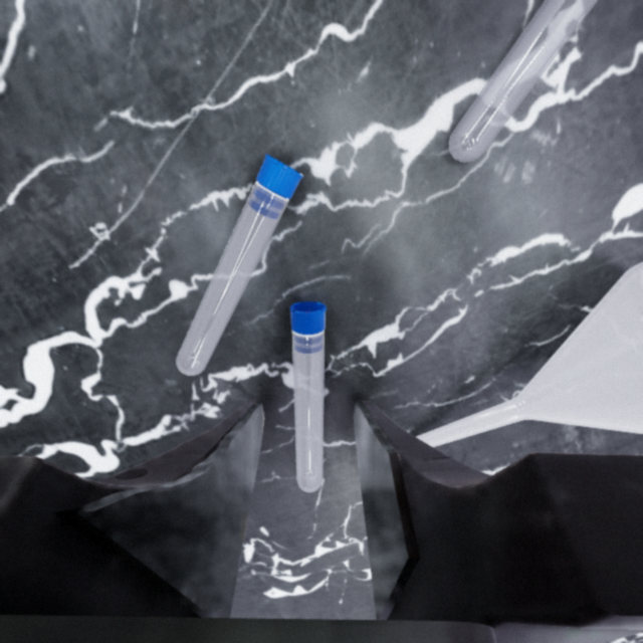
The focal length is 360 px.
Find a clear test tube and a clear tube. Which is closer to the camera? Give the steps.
Clear test tube: pixel (501, 90), depth ~ 10.3 cm
Clear tube: pixel (308, 372), depth ~ 13.5 cm
Comparison: 10.3 < 13.5
Closer: clear test tube
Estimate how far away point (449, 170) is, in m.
0.122
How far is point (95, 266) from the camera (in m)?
0.134
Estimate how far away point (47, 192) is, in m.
0.125
